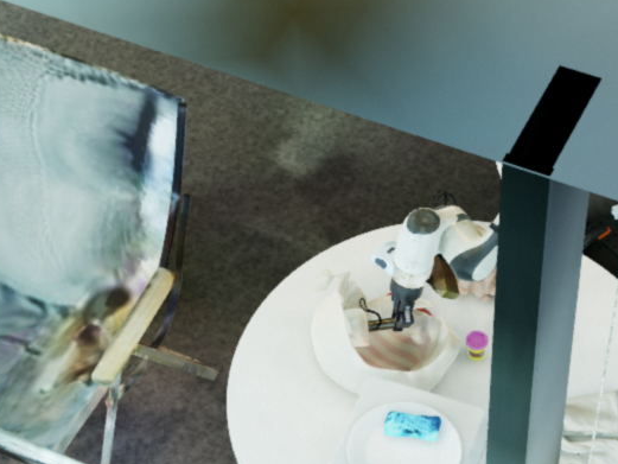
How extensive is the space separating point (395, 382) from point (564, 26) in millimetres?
1603

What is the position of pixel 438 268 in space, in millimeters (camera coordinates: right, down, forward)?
(282, 80, 3916)

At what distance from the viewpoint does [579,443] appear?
12.633 ft

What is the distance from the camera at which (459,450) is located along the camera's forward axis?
3.68m

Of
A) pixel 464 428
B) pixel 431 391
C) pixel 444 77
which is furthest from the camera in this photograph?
pixel 431 391

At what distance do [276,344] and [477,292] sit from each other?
48.1cm

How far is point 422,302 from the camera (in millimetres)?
4086

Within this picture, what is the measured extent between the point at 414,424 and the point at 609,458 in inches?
17.73

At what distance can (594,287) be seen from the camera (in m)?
4.16

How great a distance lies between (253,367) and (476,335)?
0.51 meters

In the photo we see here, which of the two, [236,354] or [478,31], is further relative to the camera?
[236,354]

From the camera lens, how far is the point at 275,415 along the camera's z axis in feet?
13.02

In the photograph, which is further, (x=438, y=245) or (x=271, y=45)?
(x=438, y=245)

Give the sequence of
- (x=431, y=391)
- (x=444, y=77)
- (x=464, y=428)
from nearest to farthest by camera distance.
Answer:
(x=444, y=77) < (x=464, y=428) < (x=431, y=391)

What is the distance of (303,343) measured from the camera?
13.429 ft

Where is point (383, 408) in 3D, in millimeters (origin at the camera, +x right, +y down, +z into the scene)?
(157, 371, 3758)

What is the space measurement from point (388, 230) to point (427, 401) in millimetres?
637

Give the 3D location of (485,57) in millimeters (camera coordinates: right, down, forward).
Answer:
(226, -223, 2298)

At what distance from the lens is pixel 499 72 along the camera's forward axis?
2279 millimetres

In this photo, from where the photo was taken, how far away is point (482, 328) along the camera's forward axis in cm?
409.8

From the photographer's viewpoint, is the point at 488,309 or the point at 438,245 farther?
the point at 488,309

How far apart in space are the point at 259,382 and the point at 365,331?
0.27 metres

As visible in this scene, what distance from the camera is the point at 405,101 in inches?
88.76
